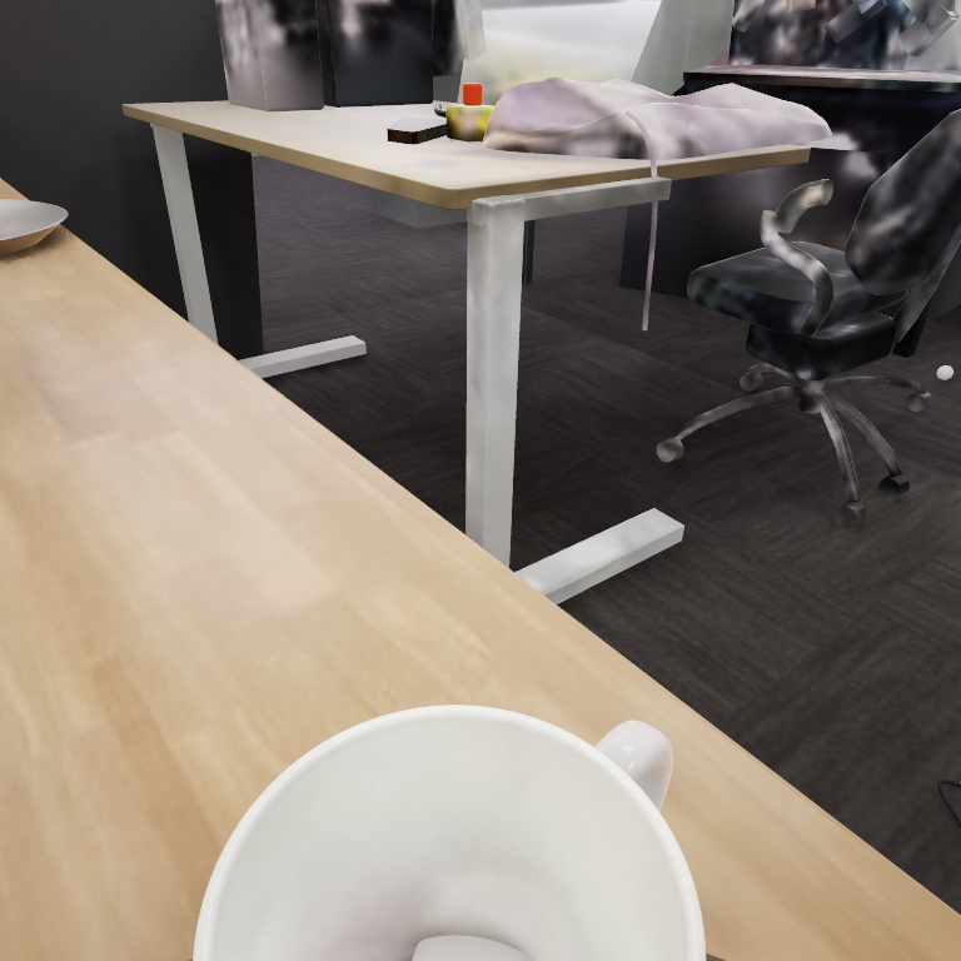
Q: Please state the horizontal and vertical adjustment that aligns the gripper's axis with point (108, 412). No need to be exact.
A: left: 0.21 m / up: 0.04 m
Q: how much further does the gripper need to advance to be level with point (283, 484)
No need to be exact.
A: 0.24 m
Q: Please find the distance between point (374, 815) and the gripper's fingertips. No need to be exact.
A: 0.03 m
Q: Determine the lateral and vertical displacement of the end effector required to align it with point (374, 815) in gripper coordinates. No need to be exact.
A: left: 0.02 m / up: 0.02 m
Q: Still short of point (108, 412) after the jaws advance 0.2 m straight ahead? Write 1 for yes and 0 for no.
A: 1
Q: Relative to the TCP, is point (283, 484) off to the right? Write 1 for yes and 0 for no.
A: 0
